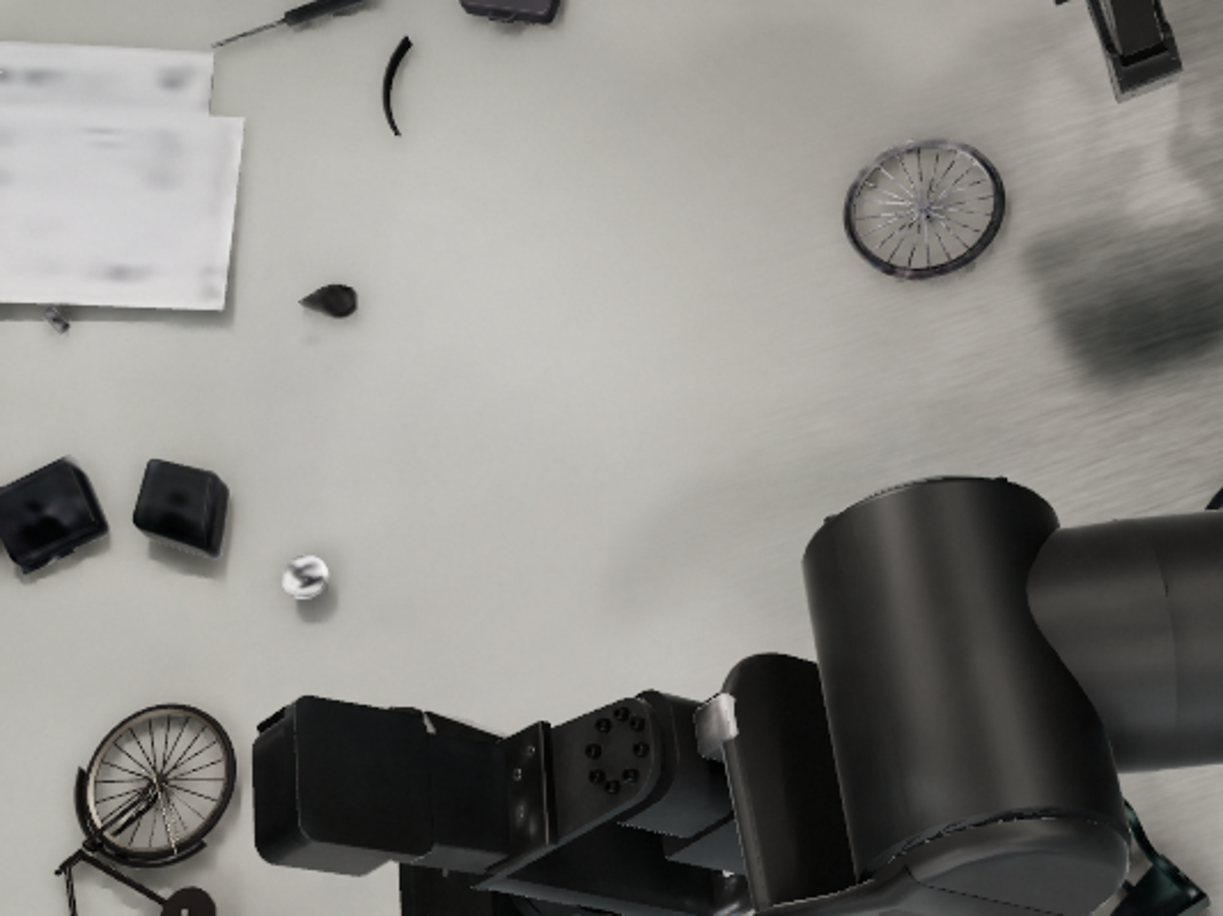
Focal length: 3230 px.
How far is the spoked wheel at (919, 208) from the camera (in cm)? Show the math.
Real size: about 6.8 cm
Endpoints: (842, 208), (1004, 208)
Apparent size = 1004 - 842 = 162 px
Depth = focal length * real size / apparent size = 3230 * 6.8 / 162 = 135.6 cm
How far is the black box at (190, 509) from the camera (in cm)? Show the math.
Real size: about 3.9 cm
Endpoints: (137, 496), (226, 519)
Apparent size = sqrt((226 - 137)^2 + (519 - 496)^2) = 92 px
Depth = focal length * real size / apparent size = 3230 * 3.9 / 92 = 136.9 cm
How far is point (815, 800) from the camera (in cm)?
96.0
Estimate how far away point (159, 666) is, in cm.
134.0
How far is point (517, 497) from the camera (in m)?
1.33
